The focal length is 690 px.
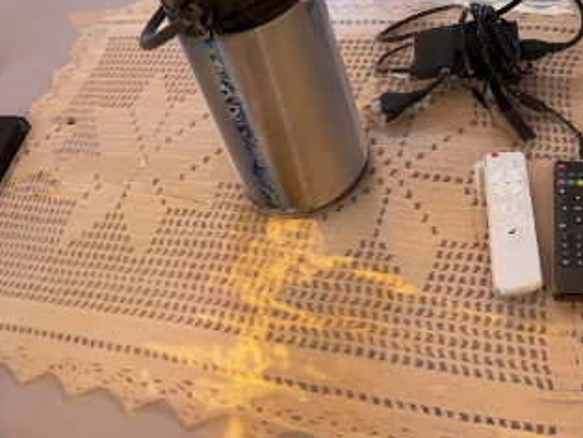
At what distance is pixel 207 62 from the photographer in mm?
518

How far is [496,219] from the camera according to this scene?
1.896ft

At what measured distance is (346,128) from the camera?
60.9 centimetres

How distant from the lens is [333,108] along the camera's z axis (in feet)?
1.906

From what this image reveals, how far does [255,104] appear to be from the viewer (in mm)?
544

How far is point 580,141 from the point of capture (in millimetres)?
618

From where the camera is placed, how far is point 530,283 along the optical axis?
53.7 cm

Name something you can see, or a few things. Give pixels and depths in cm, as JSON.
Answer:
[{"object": "black power adapter", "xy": [444, 51], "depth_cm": 68.6}, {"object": "steel thermos jug", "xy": [290, 151], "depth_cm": 58.8}, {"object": "white remote", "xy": [513, 201], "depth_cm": 58.5}]

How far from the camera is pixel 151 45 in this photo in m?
0.519
